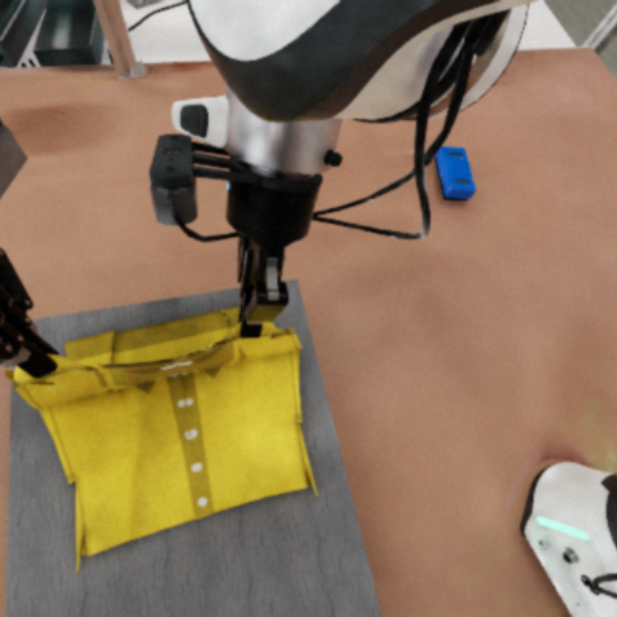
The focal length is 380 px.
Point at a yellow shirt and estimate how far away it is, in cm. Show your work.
Location: (227, 412)
Endpoints: (142, 327), (203, 516)
Size in pixels = √((203 - 142)² + (516 - 327)²) = 199 px
Real size ≈ 23.3 cm
Distance = focal length × real size / size in pixels = 380 × 23.3 / 199 = 44.5 cm
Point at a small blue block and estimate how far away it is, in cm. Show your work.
Location: (458, 185)
Endpoints: (449, 146), (460, 200)
Size in pixels = √((460 - 449)² + (200 - 146)²) = 55 px
Real size ≈ 11.4 cm
Distance = focal length × real size / size in pixels = 380 × 11.4 / 55 = 78.8 cm
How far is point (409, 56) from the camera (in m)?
0.136
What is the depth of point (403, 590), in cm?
49.7
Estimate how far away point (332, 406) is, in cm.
57.2
